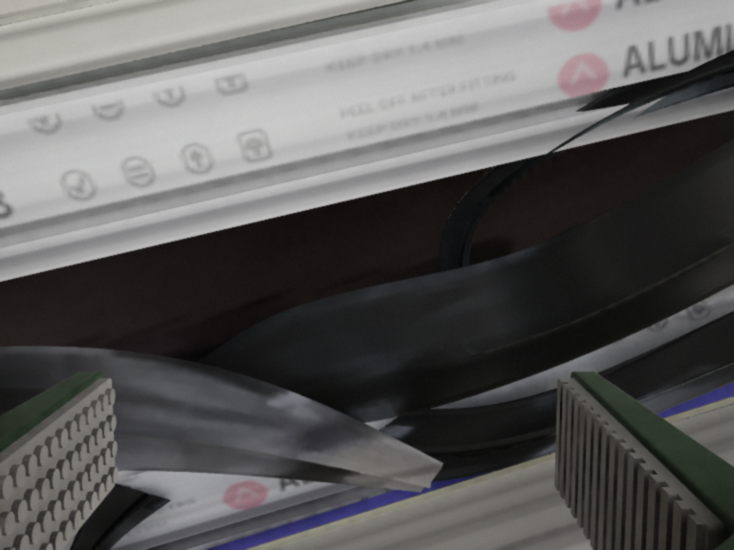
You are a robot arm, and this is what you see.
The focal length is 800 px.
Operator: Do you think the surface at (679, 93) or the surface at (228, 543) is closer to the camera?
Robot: the surface at (679, 93)
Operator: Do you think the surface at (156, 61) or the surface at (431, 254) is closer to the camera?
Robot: the surface at (156, 61)
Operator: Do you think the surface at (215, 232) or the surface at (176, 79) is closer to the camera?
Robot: the surface at (176, 79)
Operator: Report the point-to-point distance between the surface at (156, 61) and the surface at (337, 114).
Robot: about 61 millimetres
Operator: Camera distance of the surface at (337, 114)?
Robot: about 262 millimetres
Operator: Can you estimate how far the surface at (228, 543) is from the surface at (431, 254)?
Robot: about 154 millimetres
